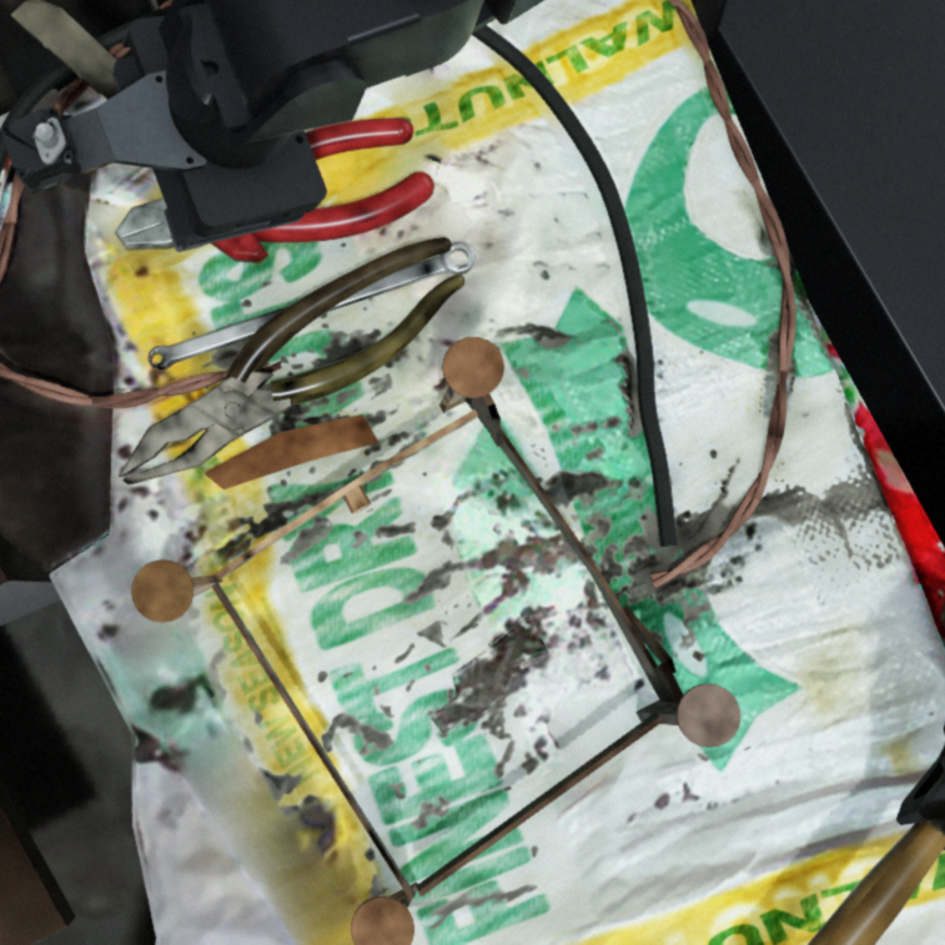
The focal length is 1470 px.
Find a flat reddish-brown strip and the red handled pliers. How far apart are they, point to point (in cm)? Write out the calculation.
Flat reddish-brown strip: pixel (353, 437), depth ≈ 82.7 cm
Red handled pliers: pixel (401, 194), depth ≈ 82.4 cm
Difference across the image ≈ 13.9 cm
Depth difference = 82.7 - 82.4 = 0.3 cm
Straight-line distance = √(difference across the image² + depth difference²) = √(13.9² + 0.3²) = 13.9 cm
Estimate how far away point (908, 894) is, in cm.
71.8
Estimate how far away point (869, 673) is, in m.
0.813
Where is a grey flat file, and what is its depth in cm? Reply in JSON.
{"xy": [76, 51], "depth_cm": 83.6}
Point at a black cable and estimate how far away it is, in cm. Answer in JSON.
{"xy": [642, 378], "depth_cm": 82.1}
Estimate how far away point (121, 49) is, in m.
0.853
